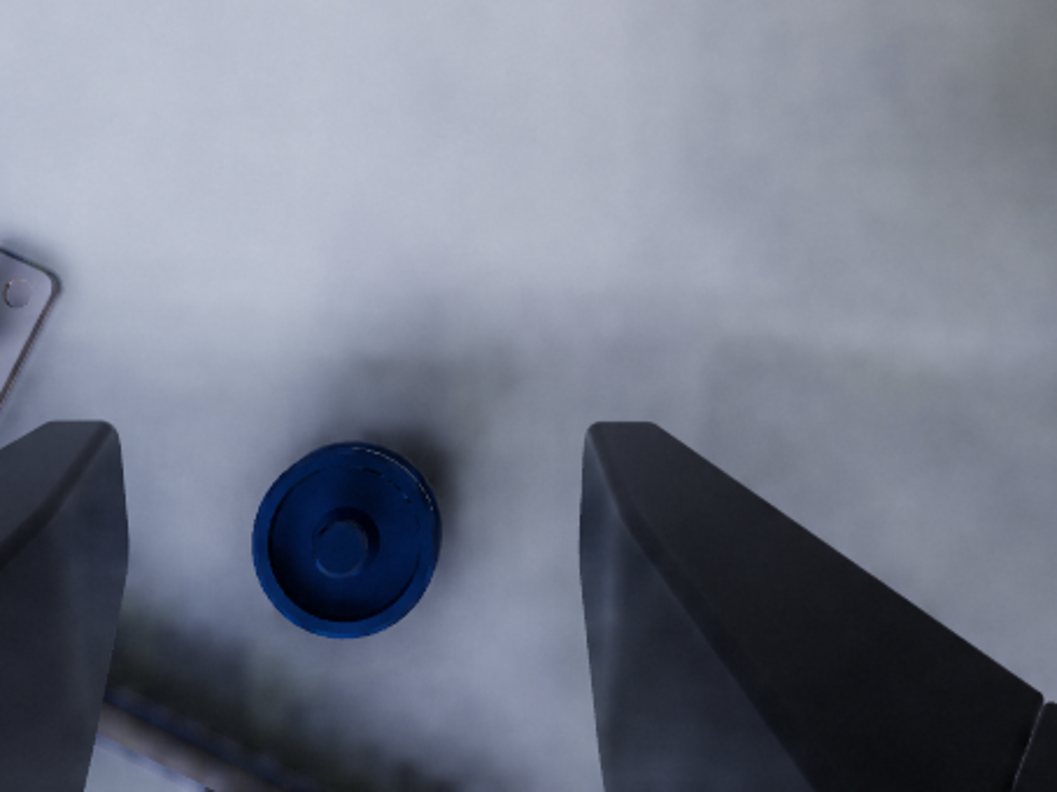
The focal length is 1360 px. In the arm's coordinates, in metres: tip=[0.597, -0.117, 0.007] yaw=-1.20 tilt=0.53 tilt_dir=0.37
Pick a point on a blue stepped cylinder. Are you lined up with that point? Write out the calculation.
Blue stepped cylinder: pixel (362, 499)
Where the gripper would land: (362, 491)
Offset right in the image ≈ 0.001 m
Offset up in the image ≈ 0.000 m
Image right, in the arm's axes = (cos(yaw), sin(yaw)) = (cos(-1.20), sin(-1.20)) = (0.362, -0.932)
Image up, in the arm's axes = (-sin(yaw), cos(yaw)) = (0.932, 0.362)
Move = offset right × image right + offset up × image up = 0.001 × (0.362, -0.932) + 0.000 × (0.932, 0.362) = (0.000, -0.001) m
Goal = tip + move = (0.597, -0.117) + (0.000, -0.001) = (0.597, -0.118) m
Length of the move = √(0.000² + (-0.001)²) = 0.001 m
Lined up (within 0.02 m)? 0.001 < 0.02, so yes
